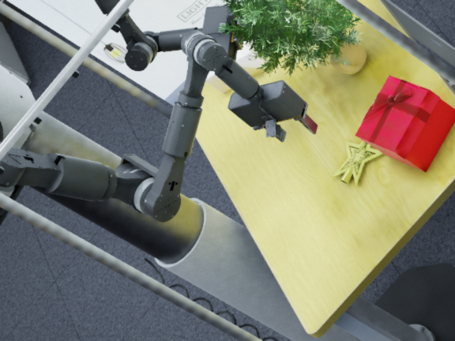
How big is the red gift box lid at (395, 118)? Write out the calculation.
Real size ≈ 15.6 cm
Edges: (379, 148), (414, 84)
Size in the image = sqrt((414 - 379)^2 + (148 - 84)^2) = 73 px
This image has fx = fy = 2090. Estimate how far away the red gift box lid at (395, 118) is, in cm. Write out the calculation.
Distance = focal length * real size / size in the image = 2090 * 15.6 / 73 = 446.6 cm
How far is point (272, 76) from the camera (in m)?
5.037
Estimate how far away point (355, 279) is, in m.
4.460
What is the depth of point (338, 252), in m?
4.543
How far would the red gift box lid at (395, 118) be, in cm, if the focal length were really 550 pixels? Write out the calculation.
Distance = focal length * real size / size in the image = 550 * 15.6 / 73 = 117.5 cm
